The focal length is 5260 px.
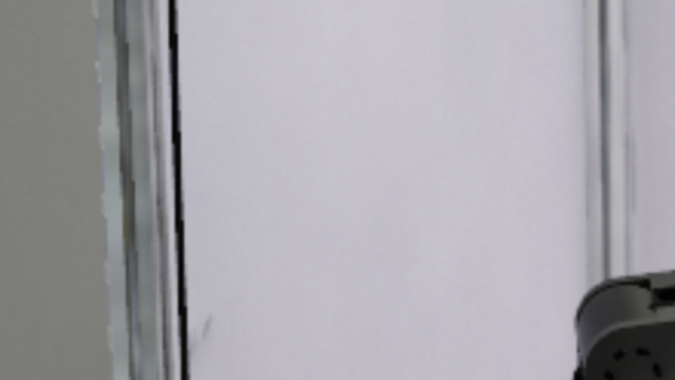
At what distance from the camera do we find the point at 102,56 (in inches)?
123.18

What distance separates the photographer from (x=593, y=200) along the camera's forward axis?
4.199 meters

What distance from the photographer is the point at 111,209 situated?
10.367 feet

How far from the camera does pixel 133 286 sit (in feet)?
10.442

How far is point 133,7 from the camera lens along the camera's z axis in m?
3.112

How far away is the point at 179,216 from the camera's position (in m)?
3.153

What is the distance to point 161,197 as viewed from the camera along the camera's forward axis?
3169mm
